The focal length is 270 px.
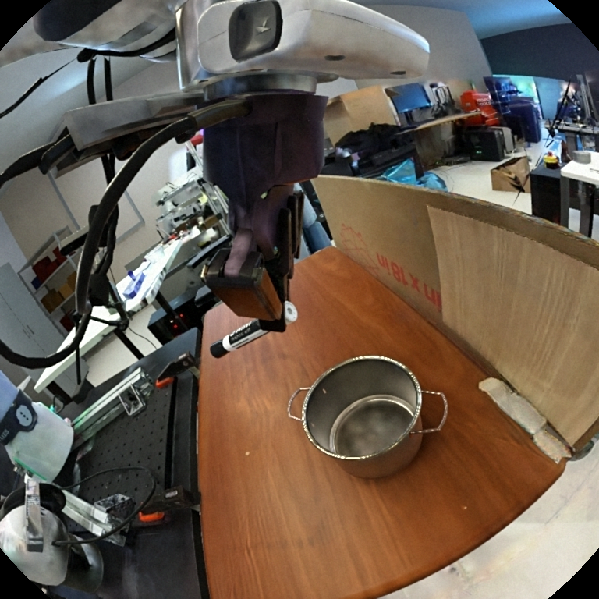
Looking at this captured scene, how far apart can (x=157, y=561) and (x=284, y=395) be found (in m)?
0.29

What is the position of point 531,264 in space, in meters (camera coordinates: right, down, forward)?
(0.157, -0.024, 0.132)

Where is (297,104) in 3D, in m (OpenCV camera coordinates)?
(-0.001, -0.090, 0.101)

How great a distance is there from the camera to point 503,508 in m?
0.12

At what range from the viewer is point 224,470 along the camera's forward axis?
25.7cm

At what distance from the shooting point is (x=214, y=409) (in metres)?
0.34

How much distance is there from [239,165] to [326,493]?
10.24 inches

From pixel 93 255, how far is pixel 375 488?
25.1 cm

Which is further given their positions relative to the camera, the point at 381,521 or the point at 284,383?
the point at 284,383

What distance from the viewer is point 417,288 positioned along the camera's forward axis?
13.15 inches

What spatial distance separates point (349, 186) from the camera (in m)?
0.38

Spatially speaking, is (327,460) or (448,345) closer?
(327,460)

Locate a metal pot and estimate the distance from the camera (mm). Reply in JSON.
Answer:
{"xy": [381, 423], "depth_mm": 235}

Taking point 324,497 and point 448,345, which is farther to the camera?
point 448,345

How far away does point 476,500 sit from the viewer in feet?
0.45

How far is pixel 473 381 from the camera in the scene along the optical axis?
222 millimetres

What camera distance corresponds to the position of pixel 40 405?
32.5 centimetres

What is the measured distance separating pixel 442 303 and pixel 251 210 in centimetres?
25.2

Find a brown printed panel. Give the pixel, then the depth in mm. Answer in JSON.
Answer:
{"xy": [506, 316], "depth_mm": 181}
